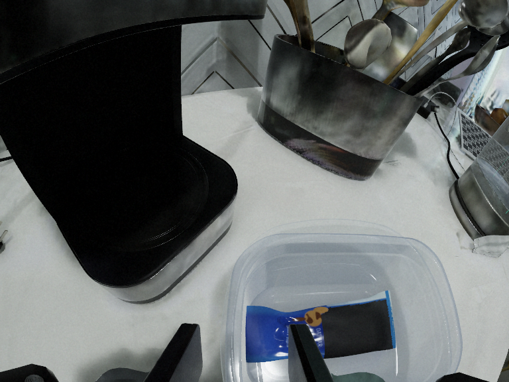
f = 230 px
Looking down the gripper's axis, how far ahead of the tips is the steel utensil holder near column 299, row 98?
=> 16.9 cm.
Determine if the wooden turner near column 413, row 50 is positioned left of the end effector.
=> No.
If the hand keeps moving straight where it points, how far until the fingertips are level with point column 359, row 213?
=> 17.2 cm.
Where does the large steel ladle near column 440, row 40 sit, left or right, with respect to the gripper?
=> Right.
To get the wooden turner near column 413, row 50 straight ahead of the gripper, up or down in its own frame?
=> Up.
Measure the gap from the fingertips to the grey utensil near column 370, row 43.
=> 27.8 cm.
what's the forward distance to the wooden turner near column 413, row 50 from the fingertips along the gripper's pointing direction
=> 10.8 cm.
